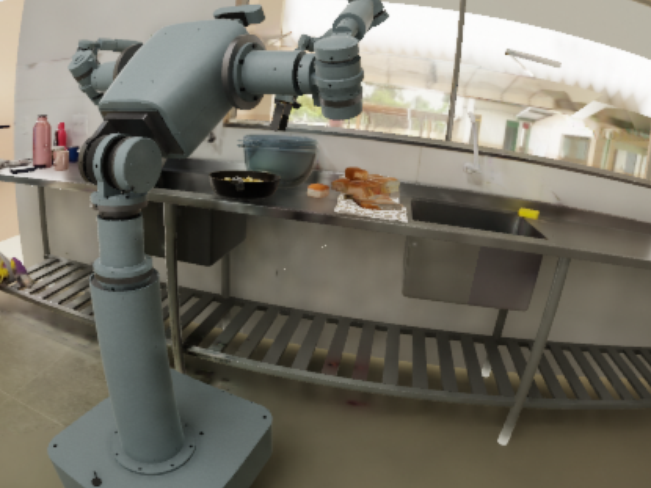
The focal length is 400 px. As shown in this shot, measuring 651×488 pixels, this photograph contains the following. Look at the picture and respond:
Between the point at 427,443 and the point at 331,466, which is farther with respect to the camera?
the point at 427,443

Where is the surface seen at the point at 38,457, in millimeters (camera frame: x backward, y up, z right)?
(-1114, -806, -1098)

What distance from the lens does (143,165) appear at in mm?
709

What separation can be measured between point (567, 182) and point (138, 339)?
1.83 meters

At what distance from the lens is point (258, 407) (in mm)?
1177

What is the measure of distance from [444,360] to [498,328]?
385 millimetres

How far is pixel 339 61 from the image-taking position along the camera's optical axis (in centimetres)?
67.4

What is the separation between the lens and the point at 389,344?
180.0 cm

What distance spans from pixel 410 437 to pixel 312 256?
38.30 inches

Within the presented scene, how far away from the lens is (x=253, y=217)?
6.581 ft

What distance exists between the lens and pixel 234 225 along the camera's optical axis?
1749mm

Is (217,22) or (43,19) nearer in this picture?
(217,22)

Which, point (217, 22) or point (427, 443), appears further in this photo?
point (427, 443)

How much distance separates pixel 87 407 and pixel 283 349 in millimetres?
925

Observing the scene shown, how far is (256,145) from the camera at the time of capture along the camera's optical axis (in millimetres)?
1555

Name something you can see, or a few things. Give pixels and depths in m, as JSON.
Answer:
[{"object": "black frying pan", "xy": [265, 190], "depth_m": 1.405}, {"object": "blue bowl", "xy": [298, 157], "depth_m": 1.583}, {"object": "crumpled sheet", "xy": [344, 200], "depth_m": 1.516}, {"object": "pink thermos flask", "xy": [44, 135], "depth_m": 1.732}]

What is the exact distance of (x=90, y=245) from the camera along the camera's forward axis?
2282 millimetres

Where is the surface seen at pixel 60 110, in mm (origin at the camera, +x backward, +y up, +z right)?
(-2064, 812, -1677)
